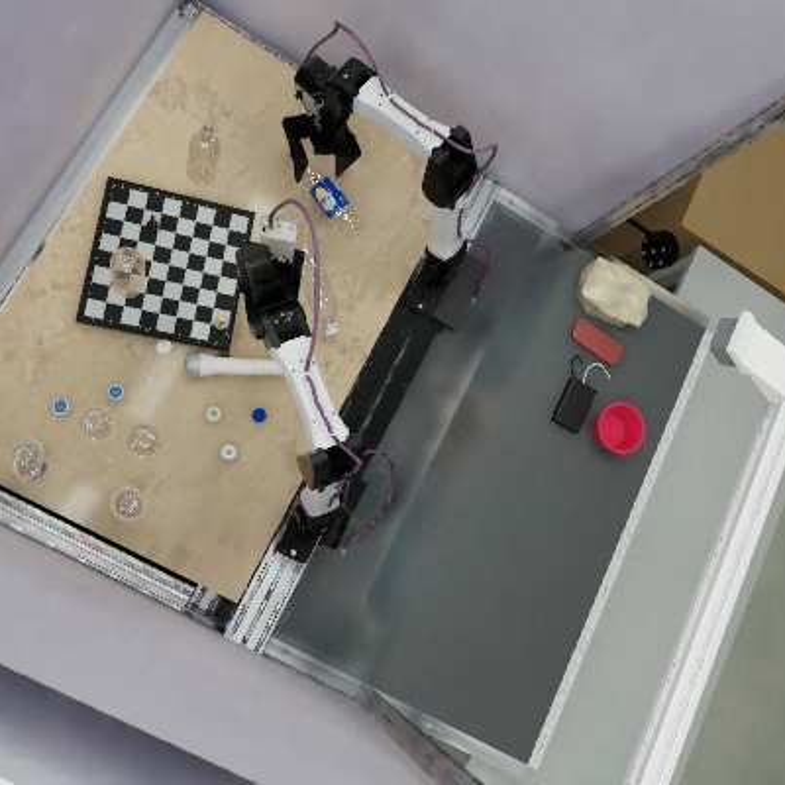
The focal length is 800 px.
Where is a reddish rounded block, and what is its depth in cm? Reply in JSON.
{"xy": [593, 338], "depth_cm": 191.7}
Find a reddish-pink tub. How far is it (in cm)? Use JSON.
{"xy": [627, 422], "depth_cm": 191.0}
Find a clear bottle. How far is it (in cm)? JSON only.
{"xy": [26, 468], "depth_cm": 139.0}
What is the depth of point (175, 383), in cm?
167.2
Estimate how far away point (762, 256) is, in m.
2.216
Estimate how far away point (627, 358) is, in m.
1.952
